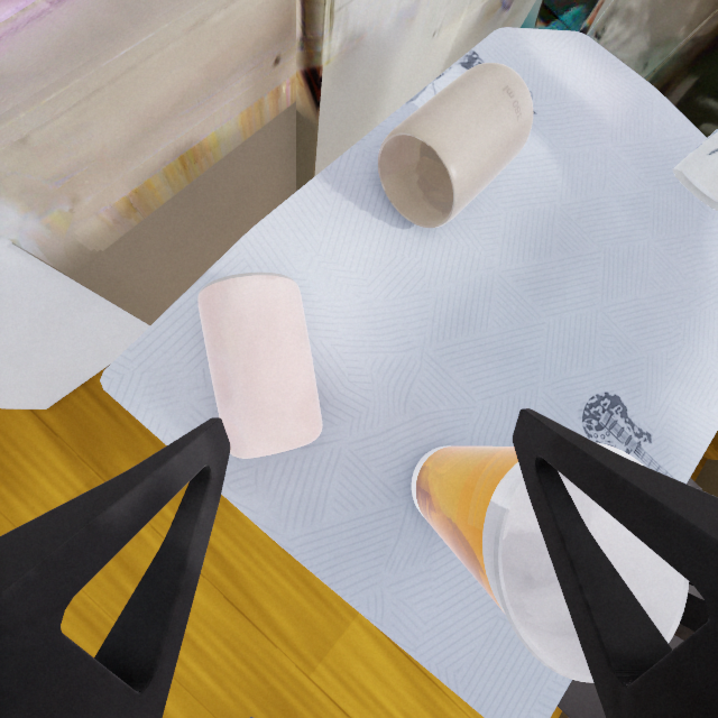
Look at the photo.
Question: Depth to the spot at [552, 620], please. I need it in meters. Just the number.
Answer: 0.154

Question: What distance separates the spot at [57, 344] from the camera (meters)? Just the number.
Answer: 0.671

Question: The spot at [524, 619] — depth (meters)? Just the number.
Answer: 0.150

Question: Compute the depth of the spot at [282, 291] in camera coordinates. I need it in meters. Just the number.
Answer: 0.204

Question: What's the depth of the spot at [637, 706] in this frame (meters)? Just the number.
Answer: 0.066

